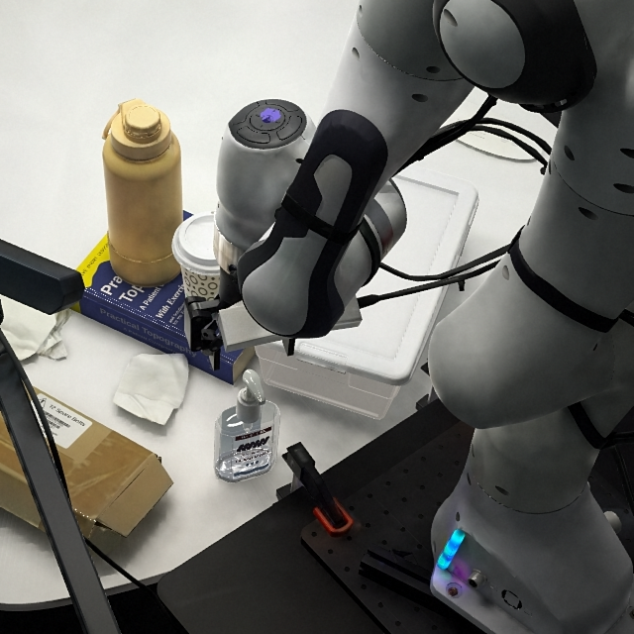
Check which of pixel (523, 386) and the tan water bottle at (131, 190) is farther from the camera. tan water bottle at (131, 190)
dist the clear pump bottle at (235, 456) to the tan water bottle at (131, 190) (metres)? No need to be exact. Just the number. 0.3
Which is farther away in this picture, the white napkin at (162, 371) or pixel (522, 138)? pixel (522, 138)
camera to pixel (497, 567) distance pls
I need it in metres. No need to be exact. Just the number. 1.4
Depth of pixel (446, 607) from the viewer (metres)? No need to be exact. Just the number. 1.5
How far away does the clear pump bottle at (235, 456) sit from the point where this was shot (metres)? No need to be exact. Just the number. 1.7
I'm trying to tell which is farther from the camera, pixel (181, 8) or pixel (458, 52). pixel (181, 8)
